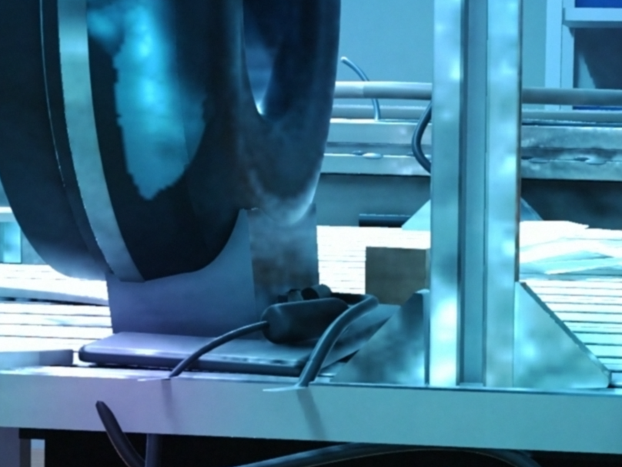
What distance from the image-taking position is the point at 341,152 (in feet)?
5.005

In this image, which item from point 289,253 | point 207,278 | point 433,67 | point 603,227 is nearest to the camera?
point 433,67

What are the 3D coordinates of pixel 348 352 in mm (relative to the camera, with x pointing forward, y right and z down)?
(782, 14, 45)

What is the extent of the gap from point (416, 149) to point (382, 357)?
77.0 centimetres

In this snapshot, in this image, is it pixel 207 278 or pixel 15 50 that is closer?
pixel 15 50

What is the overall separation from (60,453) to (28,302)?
0.195 m

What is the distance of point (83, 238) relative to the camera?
0.762 metres

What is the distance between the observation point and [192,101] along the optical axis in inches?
28.41

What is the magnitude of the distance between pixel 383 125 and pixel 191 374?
2.620 feet

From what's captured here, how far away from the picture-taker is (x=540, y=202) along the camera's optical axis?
59.38 inches

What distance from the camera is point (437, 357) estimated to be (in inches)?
28.05

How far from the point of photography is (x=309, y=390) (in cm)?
71.5

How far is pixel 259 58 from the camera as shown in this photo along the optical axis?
0.866 m

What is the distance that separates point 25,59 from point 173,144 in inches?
2.35

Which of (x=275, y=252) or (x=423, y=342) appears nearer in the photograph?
(x=423, y=342)

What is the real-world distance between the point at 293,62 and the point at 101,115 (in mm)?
161

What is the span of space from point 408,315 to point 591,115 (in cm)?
120.1

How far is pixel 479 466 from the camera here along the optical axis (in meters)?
0.750

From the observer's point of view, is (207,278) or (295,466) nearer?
(295,466)

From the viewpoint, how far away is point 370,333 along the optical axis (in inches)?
32.22

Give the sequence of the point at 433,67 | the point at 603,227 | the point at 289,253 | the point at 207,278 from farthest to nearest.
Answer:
the point at 603,227
the point at 289,253
the point at 207,278
the point at 433,67

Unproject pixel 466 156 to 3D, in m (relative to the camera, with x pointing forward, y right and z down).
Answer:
(0.716, 0.054, -0.027)

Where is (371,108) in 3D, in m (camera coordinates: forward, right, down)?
(1.795, 0.053, -0.109)
